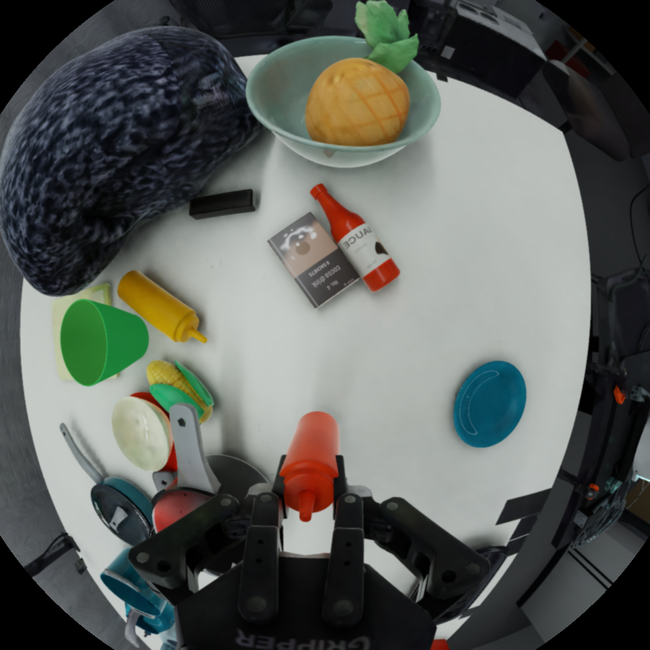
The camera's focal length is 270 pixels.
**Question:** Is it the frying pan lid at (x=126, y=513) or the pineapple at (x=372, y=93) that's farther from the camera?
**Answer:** The frying pan lid is the farther one.

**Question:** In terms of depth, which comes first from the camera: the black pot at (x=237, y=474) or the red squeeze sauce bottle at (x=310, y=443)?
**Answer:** The red squeeze sauce bottle is nearer the lens.

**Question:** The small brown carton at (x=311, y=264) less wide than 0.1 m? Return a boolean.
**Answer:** true

